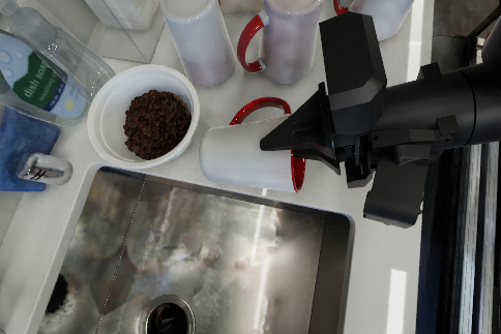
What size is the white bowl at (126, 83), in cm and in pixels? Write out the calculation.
Physical size ≈ 15.5 cm
Opposite edges: (88, 116), (198, 116)
Size in pixels = 198 - 88 = 110 px
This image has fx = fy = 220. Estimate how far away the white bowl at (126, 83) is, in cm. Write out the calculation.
Depth = focal length · physical size / size in pixels = 220 · 15.5 / 110 = 31.0 cm
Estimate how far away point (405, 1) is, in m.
0.311
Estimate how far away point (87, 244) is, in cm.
38.7
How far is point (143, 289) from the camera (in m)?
0.475
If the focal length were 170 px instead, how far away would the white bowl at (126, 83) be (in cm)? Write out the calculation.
Depth = focal length · physical size / size in pixels = 170 · 15.5 / 110 = 24.0 cm
